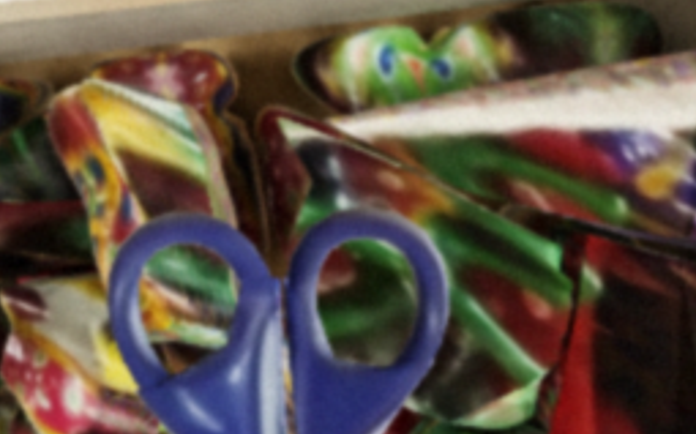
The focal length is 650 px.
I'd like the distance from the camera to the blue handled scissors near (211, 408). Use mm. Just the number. 131
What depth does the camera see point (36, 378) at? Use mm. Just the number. 220
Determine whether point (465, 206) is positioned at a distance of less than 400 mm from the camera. Yes
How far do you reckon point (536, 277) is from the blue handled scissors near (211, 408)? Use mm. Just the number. 122
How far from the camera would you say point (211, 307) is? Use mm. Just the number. 187
